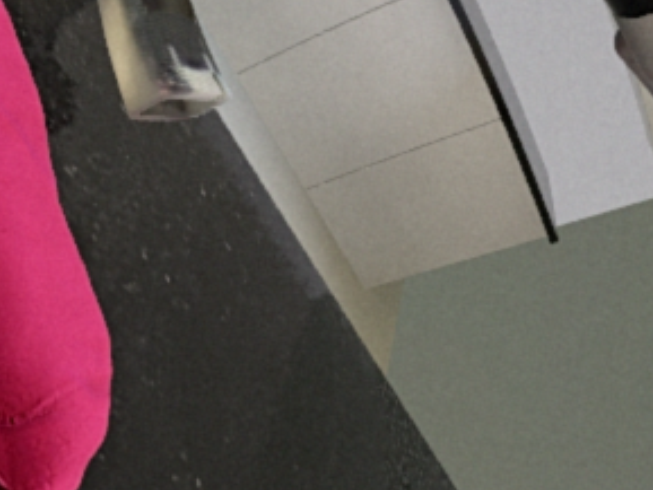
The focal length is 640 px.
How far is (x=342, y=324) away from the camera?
619mm

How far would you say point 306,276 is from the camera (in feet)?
1.916

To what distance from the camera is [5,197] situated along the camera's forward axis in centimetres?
30.3

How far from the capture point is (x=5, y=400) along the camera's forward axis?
0.260 m

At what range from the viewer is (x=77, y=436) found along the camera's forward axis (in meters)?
0.287

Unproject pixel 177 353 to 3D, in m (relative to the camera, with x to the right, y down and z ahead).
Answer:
(-0.096, 0.069, 0.402)

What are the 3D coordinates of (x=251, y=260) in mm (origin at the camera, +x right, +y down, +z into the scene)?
(-60, 12, 512)

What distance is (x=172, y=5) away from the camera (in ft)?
0.850

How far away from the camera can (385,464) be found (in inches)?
24.05

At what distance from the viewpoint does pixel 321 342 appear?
573 millimetres

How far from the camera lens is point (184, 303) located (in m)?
0.423

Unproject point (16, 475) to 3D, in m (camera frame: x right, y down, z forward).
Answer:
(-0.138, 0.100, 0.249)
